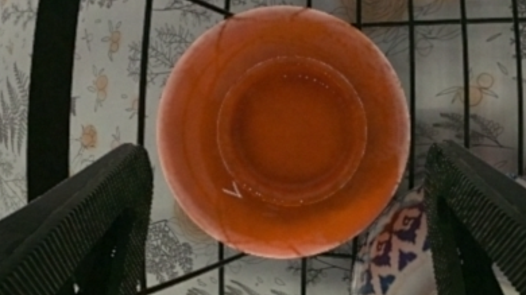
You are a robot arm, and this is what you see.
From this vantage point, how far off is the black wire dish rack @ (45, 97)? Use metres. About 0.111 meters
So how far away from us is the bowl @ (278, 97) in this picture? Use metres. About 0.142 meters
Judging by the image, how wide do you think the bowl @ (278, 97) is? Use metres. About 0.097 meters
